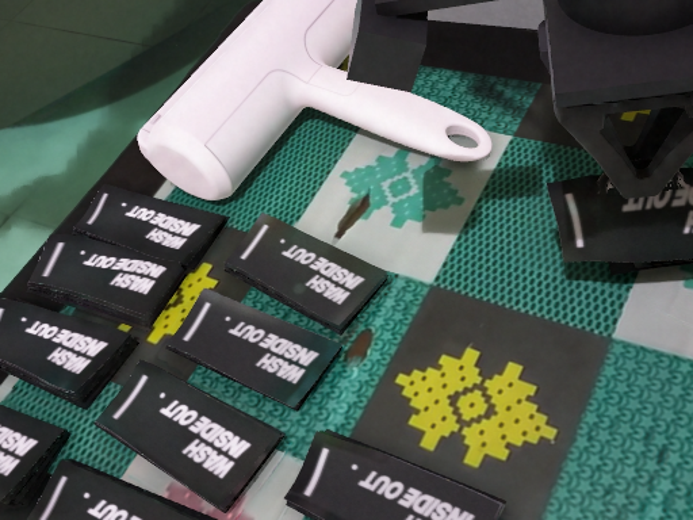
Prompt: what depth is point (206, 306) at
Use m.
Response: 0.46

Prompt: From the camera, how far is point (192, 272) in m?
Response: 0.49

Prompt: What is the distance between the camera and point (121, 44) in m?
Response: 1.14

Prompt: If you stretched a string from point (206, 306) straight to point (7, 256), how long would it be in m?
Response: 0.54

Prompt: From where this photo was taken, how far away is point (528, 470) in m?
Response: 0.37

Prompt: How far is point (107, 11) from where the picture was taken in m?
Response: 1.20

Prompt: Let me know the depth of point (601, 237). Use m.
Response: 0.39

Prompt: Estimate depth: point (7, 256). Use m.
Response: 0.92

